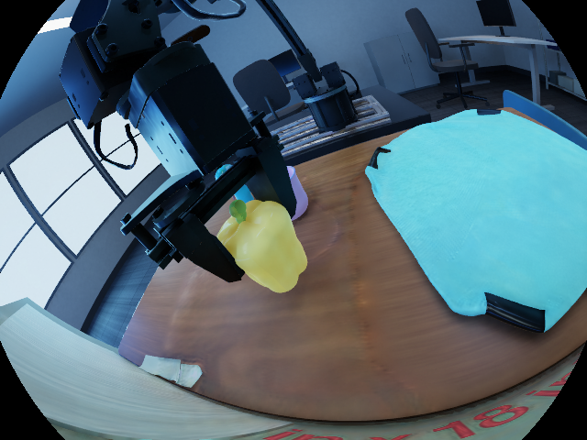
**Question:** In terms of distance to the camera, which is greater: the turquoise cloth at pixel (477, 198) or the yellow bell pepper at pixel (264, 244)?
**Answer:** It would be the turquoise cloth.

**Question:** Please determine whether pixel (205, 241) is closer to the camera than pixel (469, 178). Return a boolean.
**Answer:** true

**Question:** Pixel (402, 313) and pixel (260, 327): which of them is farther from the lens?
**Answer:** Pixel (260, 327) is more distant.

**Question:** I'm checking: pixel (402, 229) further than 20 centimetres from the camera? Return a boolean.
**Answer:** false

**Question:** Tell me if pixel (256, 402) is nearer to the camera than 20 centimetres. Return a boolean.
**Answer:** true

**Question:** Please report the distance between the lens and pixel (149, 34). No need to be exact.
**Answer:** Close to 5 centimetres.

